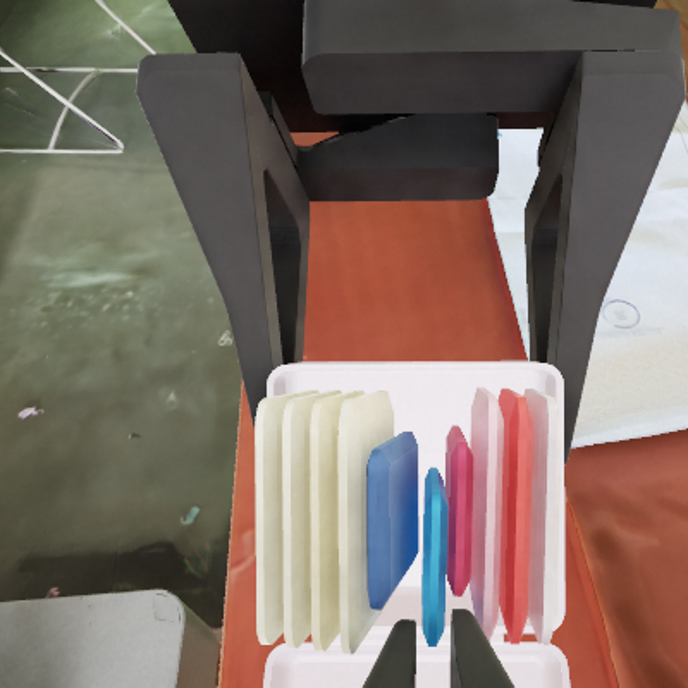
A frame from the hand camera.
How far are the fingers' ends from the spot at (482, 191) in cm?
11.5
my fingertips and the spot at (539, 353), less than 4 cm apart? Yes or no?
no
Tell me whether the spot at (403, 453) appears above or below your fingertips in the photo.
above
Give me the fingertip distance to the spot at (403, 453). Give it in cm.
3.2
